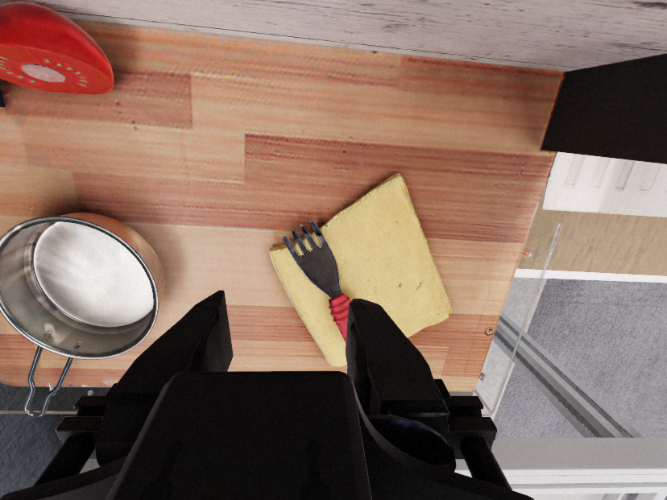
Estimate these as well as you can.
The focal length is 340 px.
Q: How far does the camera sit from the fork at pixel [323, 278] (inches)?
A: 9.4 inches.
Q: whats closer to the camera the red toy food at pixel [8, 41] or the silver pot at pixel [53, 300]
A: The red toy food.
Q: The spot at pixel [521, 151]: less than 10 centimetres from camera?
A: No.
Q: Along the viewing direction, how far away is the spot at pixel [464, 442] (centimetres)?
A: 7.9 centimetres.
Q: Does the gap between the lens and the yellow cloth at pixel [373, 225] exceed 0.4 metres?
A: No.
